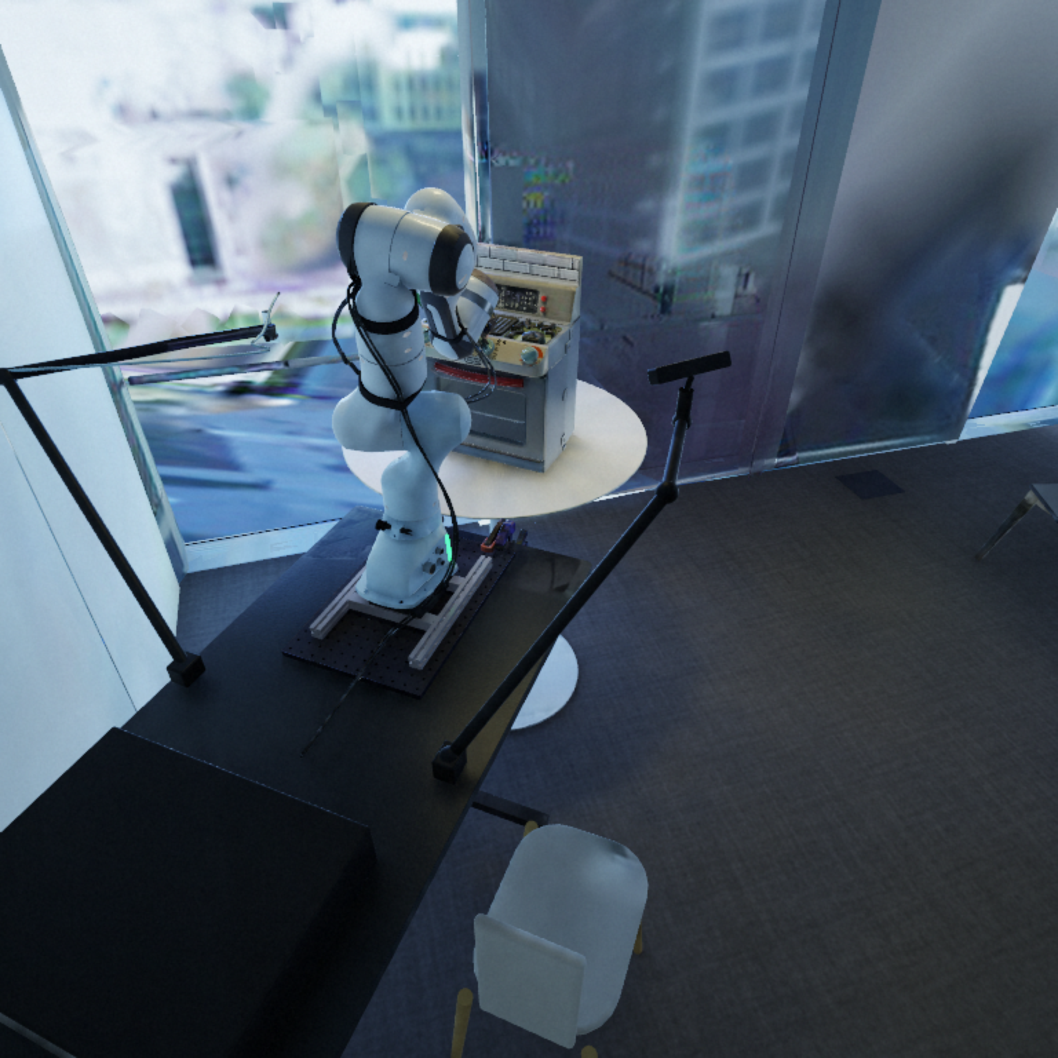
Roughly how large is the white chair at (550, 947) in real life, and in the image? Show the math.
True size: about 45.4 cm
Edge pixels: (516, 1024), (602, 837)
Apparent size = sqrt((602 - 516)^2 + (1024 - 837)^2) = 206 px
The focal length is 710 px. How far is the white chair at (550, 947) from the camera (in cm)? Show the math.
Distance = focal length * true size / apparent size = 710 * 45.4 / 206 = 156.5 cm
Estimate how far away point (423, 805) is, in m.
1.126
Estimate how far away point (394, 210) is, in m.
1.085
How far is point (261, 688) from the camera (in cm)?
132.0
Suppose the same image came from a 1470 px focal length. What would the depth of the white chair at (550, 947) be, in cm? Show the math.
Distance = focal length * true size / apparent size = 1470 * 45.4 / 206 = 324.0 cm
